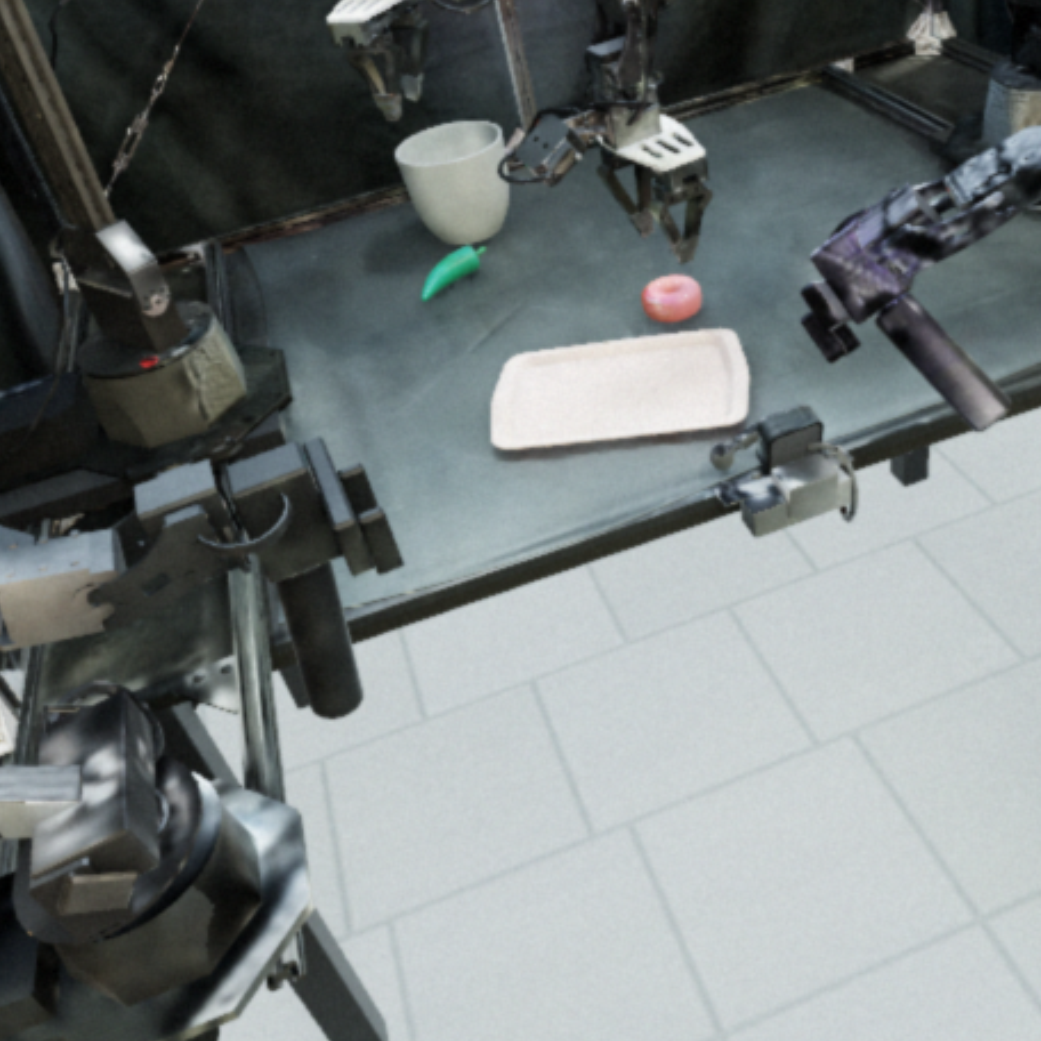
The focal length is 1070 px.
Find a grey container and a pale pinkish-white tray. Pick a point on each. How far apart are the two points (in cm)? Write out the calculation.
Grey container: at (450, 188), depth ≈ 119.3 cm
Pale pinkish-white tray: at (638, 368), depth ≈ 99.1 cm
Offset across the image ≈ 29.8 cm
Depth offset = 119.3 - 99.1 = 20.2 cm
Total distance = √(offset across the image² + depth offset²) = √(29.8² + 20.2²) = 36.0 cm
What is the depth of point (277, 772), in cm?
67.4
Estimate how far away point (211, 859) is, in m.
0.550
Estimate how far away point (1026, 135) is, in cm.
63.5
